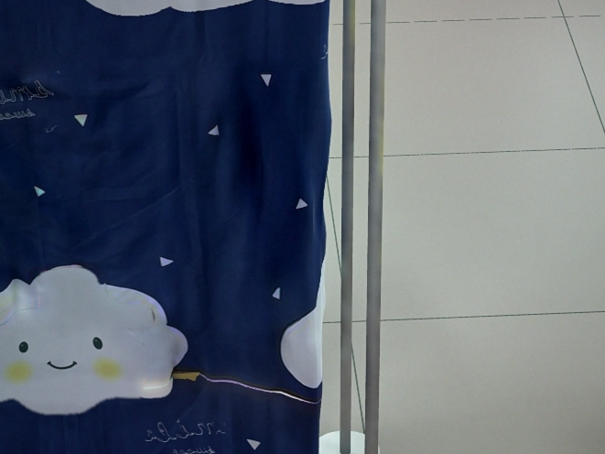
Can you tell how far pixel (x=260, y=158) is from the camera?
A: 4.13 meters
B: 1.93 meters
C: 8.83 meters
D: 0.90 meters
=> A
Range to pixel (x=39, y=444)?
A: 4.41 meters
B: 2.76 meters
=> A
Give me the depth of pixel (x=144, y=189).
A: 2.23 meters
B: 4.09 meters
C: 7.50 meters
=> B
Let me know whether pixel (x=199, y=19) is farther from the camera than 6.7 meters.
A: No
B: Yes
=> A
